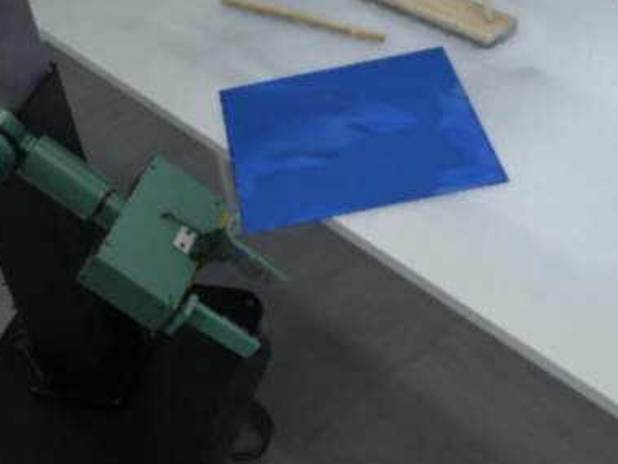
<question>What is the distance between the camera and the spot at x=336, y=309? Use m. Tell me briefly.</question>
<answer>Maybe 2.61 m.</answer>
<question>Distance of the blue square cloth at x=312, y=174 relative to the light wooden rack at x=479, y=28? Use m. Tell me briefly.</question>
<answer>The distance is about 0.44 m.</answer>
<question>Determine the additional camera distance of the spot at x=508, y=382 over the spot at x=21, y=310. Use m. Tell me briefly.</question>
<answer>About 0.51 m.</answer>
